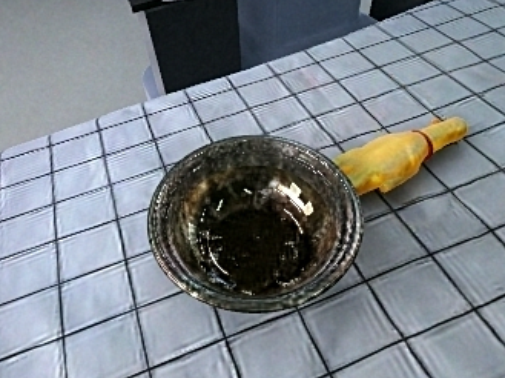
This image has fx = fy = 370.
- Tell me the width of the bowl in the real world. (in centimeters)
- 12.9cm
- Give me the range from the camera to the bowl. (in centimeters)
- 26.7cm
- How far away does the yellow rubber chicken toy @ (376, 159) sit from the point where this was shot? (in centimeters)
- 25.9cm
